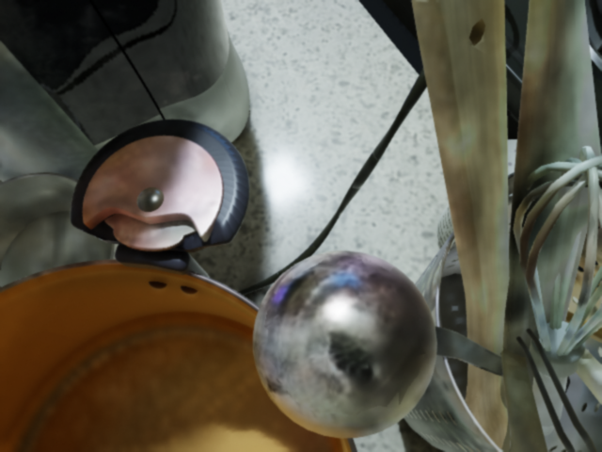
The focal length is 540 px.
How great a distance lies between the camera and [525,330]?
24.7 centimetres

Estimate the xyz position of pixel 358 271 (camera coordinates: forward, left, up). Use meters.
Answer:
(0.156, -0.017, -0.013)

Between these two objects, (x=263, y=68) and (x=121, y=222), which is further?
(x=263, y=68)

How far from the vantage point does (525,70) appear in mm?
157

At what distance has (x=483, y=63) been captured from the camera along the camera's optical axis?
13.7 cm

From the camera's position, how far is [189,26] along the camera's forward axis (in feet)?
0.963

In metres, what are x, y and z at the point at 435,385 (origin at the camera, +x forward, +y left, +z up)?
(0.200, -0.050, -0.059)

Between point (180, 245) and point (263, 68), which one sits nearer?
point (180, 245)

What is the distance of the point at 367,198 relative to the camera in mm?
391

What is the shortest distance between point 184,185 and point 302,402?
118mm

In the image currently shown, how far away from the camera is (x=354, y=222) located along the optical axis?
1.263 ft

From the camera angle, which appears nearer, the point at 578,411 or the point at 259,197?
the point at 578,411

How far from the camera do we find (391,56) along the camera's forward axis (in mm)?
428

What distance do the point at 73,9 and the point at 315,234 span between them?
20.6cm

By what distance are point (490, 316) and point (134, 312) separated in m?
0.222

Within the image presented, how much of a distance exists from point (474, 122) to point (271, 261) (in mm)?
249

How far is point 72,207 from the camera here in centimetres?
23.7
